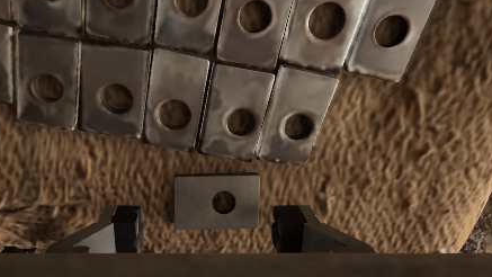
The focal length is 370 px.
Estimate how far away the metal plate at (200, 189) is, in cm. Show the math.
Physical size ≈ 3.8 cm
Edges: (173, 200), (258, 200)
Size in the image = 258 − 173 = 85 px
Depth = focal length × physical size ÷ size in the image = 370 × 3.8 ÷ 85 = 16.5 cm
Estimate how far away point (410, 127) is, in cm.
15.3
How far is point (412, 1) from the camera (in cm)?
13.3
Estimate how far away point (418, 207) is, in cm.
16.7
